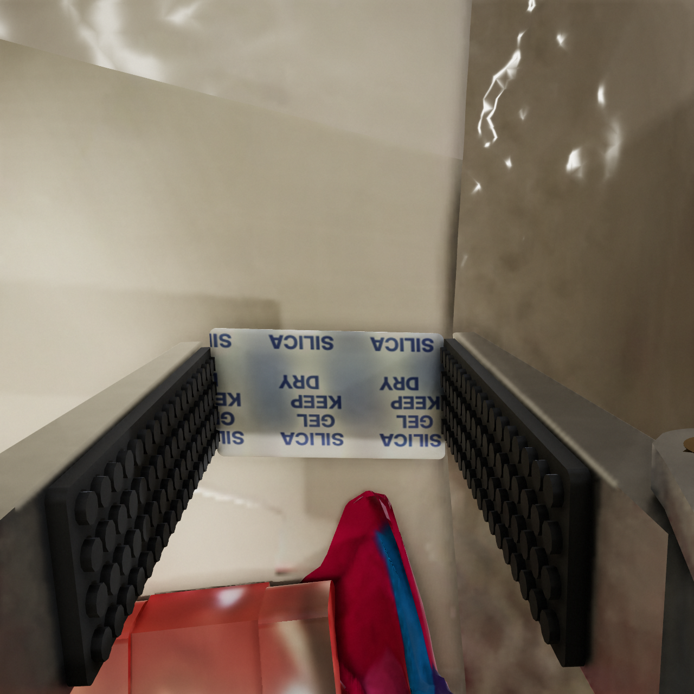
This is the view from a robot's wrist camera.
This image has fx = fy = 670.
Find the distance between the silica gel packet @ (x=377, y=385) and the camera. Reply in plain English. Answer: Roughly 0.130 m from the viewpoint.
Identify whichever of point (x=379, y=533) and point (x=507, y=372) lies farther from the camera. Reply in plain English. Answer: Point (x=379, y=533) is the more distant one.
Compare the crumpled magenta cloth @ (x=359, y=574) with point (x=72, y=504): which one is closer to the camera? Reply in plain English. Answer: Looks like point (x=72, y=504).
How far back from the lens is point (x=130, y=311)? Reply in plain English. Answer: The camera is 0.162 m from point (x=130, y=311).
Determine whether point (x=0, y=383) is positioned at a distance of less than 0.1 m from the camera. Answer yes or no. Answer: No.
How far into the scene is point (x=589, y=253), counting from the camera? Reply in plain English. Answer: Its depth is about 0.143 m.
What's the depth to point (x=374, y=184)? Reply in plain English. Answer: Around 0.157 m.
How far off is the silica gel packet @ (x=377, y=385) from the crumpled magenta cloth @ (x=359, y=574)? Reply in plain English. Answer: I'd say 0.062 m.
